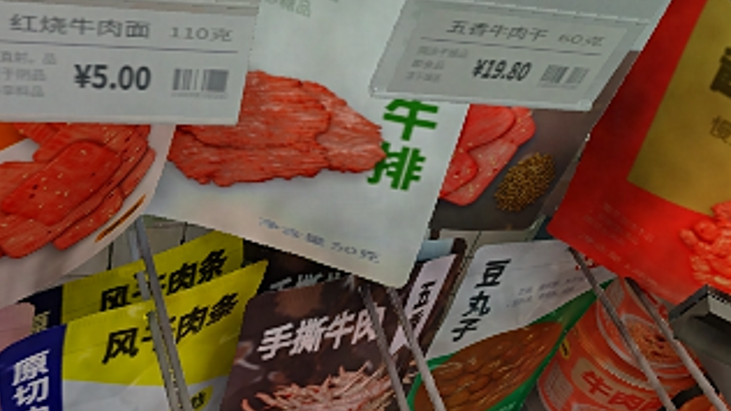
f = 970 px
Distance of the spot at column 577, row 40 from the lens?
Answer: The camera is 233 mm from the spot at column 577, row 40.
Answer this for the image: the spot at column 359, row 206 closer to the camera than the spot at column 715, row 35? Answer yes or no.
Answer: Yes.
Measure how far the spot at column 410, row 111 and the spot at column 577, row 40 are from each other.
Answer: It comes to 180 mm.
